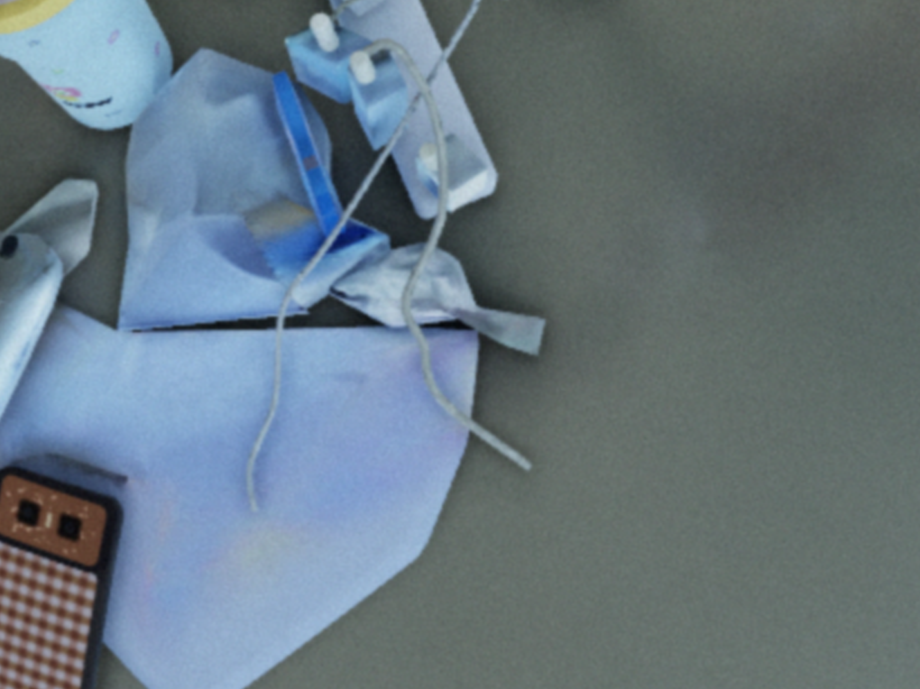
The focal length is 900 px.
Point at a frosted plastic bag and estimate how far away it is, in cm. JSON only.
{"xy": [187, 151], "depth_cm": 49.9}
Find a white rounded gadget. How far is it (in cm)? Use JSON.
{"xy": [10, 261], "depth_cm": 46.8}
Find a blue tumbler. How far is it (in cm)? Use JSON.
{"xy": [111, 77], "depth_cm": 46.5}
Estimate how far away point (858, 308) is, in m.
0.552
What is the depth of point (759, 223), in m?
0.558
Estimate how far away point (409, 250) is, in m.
0.497
